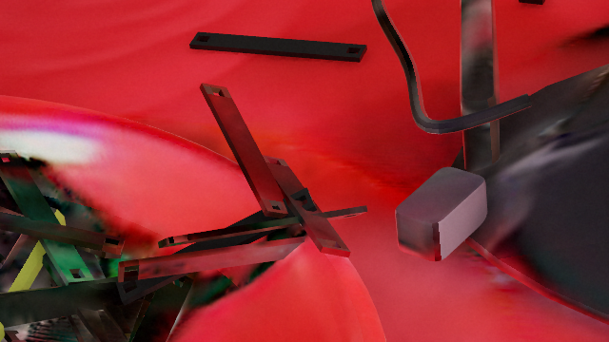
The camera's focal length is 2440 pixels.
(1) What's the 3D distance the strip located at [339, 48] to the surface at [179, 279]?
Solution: approx. 124 millimetres
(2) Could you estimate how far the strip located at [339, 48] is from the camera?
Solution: approx. 713 millimetres
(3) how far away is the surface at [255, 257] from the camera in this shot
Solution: approx. 593 millimetres
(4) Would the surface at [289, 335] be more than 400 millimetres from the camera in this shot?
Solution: yes
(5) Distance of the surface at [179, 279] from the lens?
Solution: approx. 615 millimetres
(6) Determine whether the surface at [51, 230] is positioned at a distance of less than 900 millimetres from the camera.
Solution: yes
